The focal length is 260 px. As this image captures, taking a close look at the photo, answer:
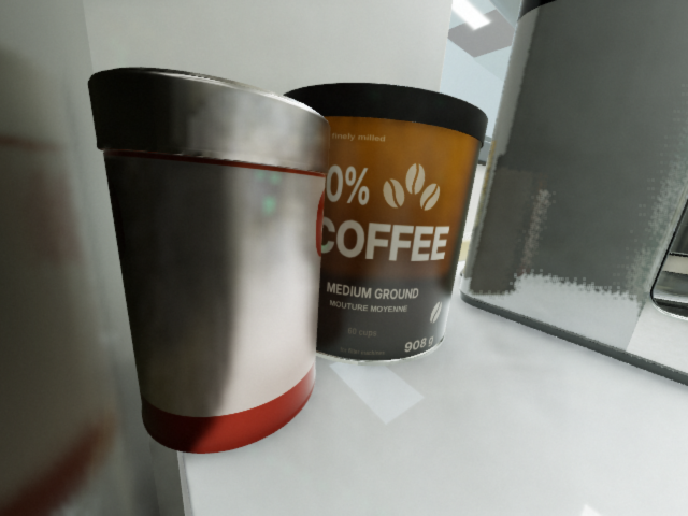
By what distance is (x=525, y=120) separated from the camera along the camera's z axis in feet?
0.734

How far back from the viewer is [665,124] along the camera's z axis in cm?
16.5

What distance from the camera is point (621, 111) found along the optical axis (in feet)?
0.591

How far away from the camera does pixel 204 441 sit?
0.373ft

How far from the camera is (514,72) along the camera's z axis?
0.229 metres

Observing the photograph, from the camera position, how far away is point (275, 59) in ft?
0.894

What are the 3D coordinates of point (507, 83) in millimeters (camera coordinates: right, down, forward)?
(153, -162, 236)

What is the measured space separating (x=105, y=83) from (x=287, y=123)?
5.3 centimetres

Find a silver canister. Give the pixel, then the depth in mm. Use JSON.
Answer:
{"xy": [173, 217], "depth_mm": 89}

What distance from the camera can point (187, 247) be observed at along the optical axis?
92 mm

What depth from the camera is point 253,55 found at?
0.260m

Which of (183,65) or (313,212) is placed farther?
(183,65)

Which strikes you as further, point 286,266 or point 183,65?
point 183,65

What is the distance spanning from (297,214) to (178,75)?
0.053m

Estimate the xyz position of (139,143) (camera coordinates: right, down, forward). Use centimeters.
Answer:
(-6.2, -3.5, 8.3)

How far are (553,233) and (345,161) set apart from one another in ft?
0.645

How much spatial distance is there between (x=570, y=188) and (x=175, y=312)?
11.05 inches

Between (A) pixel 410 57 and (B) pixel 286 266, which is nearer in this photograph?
(B) pixel 286 266
